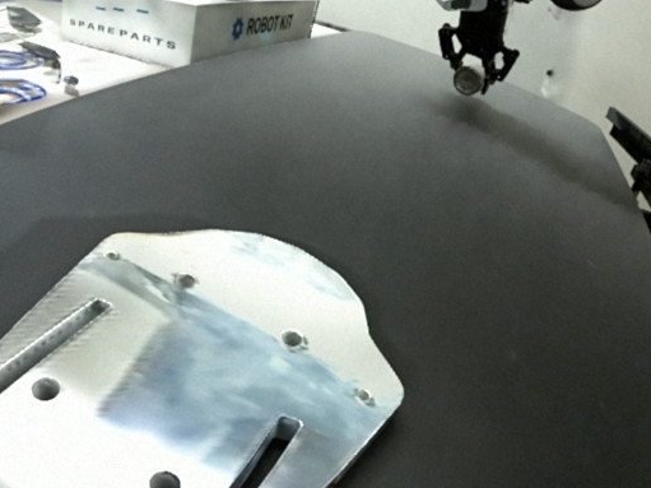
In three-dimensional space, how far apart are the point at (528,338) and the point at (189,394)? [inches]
9.3

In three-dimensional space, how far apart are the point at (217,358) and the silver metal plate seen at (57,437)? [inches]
3.2

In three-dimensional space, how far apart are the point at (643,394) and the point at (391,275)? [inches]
8.5

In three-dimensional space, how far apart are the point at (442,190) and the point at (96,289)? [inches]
13.8

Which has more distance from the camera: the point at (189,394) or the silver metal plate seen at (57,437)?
point at (189,394)

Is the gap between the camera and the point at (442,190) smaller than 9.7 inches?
no

